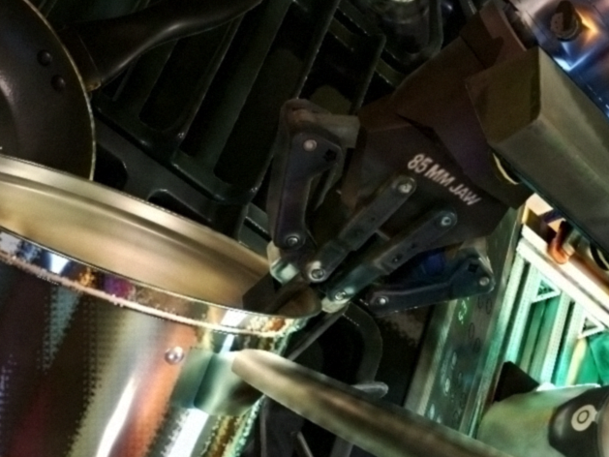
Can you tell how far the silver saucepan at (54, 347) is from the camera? 387 millimetres.
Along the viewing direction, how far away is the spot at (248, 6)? 734 millimetres.
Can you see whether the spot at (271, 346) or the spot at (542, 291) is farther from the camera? The spot at (542, 291).
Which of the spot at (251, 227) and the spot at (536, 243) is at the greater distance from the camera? The spot at (536, 243).
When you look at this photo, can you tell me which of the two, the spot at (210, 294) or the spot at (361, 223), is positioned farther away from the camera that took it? The spot at (210, 294).
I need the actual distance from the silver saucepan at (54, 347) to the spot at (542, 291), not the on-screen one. 890 millimetres.
